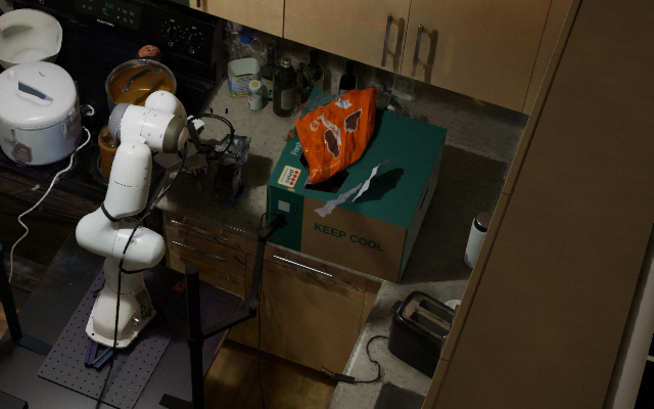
direct distance the orange plastic bag at (327, 149)–the clear plastic bottle at (246, 54): 0.56 meters.
direct distance the white rice cooker at (48, 139)–the spot at pixel (22, 242): 0.59 meters.
direct distance the spot at pixel (346, 139)–the spot at pixel (452, 59): 0.46 meters.
direct distance the spot at pixel (151, 323)–the spot at pixel (337, 219): 0.64 meters.
direct distance the spot at pixel (607, 241)–the spot at pixel (548, 31): 1.08 meters.
depth at the spot at pixel (22, 242): 4.61 meters.
distance from camera to the clear plastic bottle at (246, 54): 4.39 meters.
